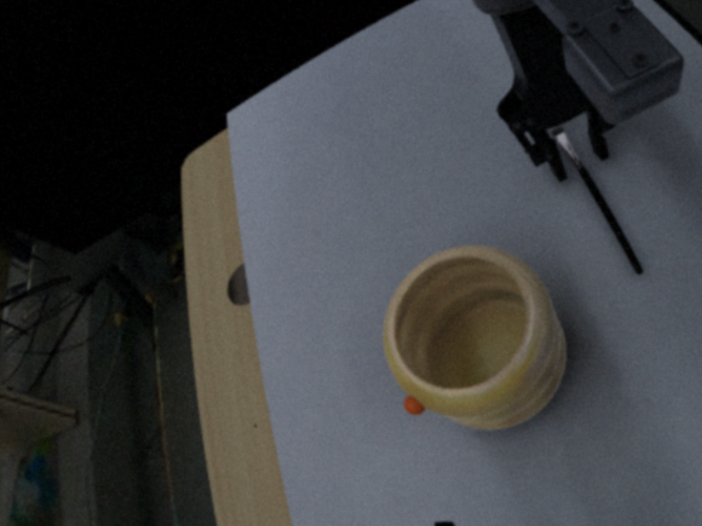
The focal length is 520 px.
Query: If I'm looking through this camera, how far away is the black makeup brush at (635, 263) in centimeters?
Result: It's 33.2 cm away.
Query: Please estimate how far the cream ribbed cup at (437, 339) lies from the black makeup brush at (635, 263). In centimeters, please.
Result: Just about 15.8 cm.
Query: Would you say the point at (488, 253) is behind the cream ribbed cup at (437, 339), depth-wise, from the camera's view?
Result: No
